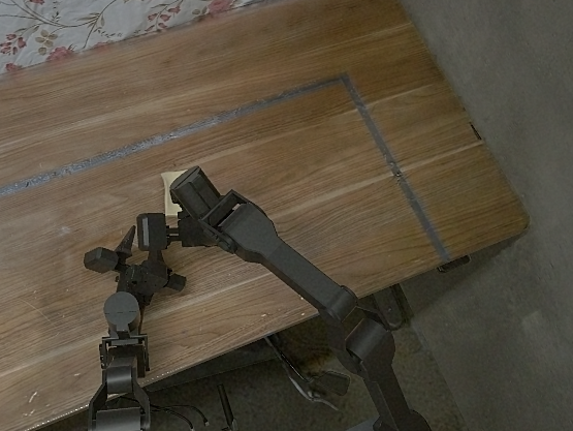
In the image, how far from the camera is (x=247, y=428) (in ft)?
7.062

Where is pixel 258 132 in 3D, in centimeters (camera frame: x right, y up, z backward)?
(-6.1, 18.1, -156.6)

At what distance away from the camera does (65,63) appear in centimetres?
157.3

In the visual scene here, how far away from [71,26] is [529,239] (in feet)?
3.620

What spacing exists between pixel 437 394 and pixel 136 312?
4.509 feet

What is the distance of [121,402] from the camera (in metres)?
2.135

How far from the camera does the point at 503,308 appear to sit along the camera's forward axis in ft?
5.942

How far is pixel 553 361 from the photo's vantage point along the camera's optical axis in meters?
1.669

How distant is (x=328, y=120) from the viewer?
5.255 ft

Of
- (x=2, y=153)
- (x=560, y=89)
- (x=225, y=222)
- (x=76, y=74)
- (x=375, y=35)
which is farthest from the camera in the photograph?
(x=375, y=35)

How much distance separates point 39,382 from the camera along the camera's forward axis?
1296mm

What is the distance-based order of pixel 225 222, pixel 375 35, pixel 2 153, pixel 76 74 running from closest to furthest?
pixel 225 222 < pixel 2 153 < pixel 76 74 < pixel 375 35

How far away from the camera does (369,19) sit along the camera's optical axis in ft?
5.682

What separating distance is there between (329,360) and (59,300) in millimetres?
1114

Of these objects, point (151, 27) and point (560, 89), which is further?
point (151, 27)

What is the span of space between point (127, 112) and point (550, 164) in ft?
2.922

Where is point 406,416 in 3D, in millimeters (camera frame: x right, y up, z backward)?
(197, -329, -1178)

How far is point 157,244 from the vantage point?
45.56 inches

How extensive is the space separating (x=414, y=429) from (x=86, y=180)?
2.643 feet

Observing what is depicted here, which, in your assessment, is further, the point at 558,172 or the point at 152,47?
the point at 152,47

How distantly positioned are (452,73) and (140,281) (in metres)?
0.908

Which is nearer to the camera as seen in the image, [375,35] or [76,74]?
[76,74]

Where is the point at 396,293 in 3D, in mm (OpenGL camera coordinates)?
(368, -258, -2391)
